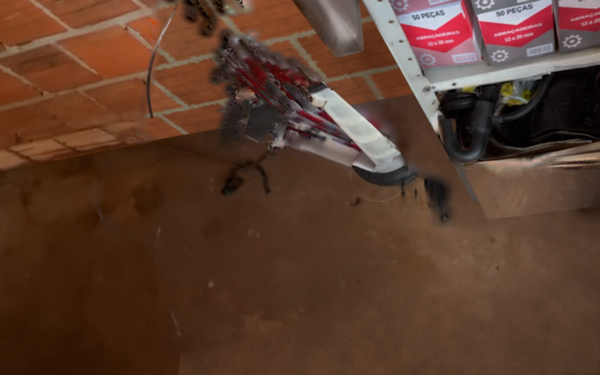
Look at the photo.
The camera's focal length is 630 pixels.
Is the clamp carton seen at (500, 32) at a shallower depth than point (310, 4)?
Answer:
No
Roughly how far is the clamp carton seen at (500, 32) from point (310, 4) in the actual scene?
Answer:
323 mm
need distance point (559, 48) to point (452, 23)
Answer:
168 mm
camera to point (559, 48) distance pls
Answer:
905 mm
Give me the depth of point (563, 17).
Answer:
833 mm
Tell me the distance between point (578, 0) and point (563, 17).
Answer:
37 mm
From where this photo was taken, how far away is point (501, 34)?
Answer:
872 mm
